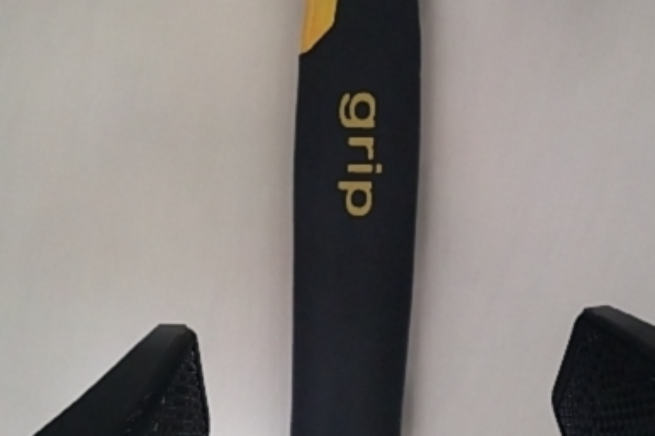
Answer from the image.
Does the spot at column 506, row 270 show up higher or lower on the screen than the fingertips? The spot at column 506, row 270 is higher in the image.
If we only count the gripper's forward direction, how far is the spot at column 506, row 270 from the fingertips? 64 millimeters from the fingertips.
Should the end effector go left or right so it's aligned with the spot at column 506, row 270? I'd say right.
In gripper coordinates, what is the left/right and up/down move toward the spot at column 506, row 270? The gripper should go 45 millimeters to the right and 18 millimeters down.
